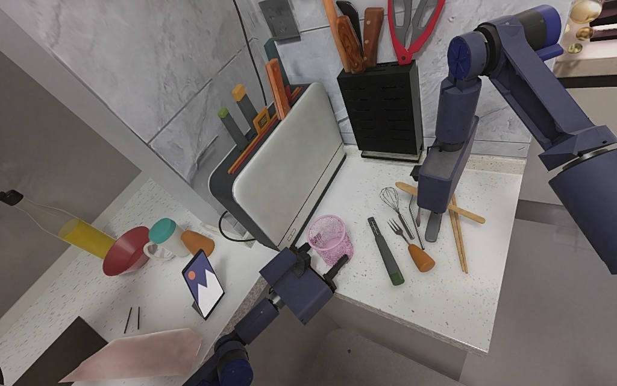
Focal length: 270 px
the cutting board holder at x=308, y=160 distance from viewpoint - 67.6 cm.
nearer item, the pink mesh utensil cup at x=332, y=243 vs the oil bottle at x=44, y=219 - The pink mesh utensil cup.
point x=335, y=31 or the black knife block at x=408, y=146 nearer camera - Point x=335, y=31.
the pink slab at x=180, y=357 depth value - 57.3 cm.
Euclidean the oil bottle at x=44, y=219–the pink mesh utensil cup at x=332, y=243 - 84.2 cm.
point x=419, y=328 distance to camera - 51.0 cm.
